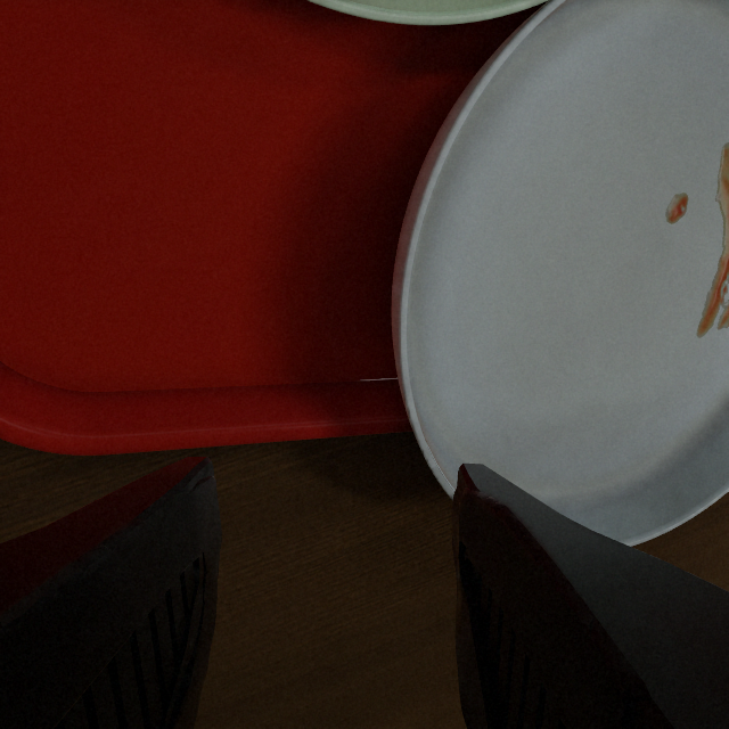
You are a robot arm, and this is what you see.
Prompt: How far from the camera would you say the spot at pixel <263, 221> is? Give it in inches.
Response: ~7.7 inches

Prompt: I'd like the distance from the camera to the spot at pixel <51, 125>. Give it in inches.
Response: ~6.5 inches

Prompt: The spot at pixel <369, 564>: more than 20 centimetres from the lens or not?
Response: yes

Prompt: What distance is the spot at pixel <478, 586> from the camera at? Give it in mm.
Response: ~89 millimetres

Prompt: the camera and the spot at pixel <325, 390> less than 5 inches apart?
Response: no

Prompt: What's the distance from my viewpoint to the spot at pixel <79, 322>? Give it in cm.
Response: ~18.7 centimetres

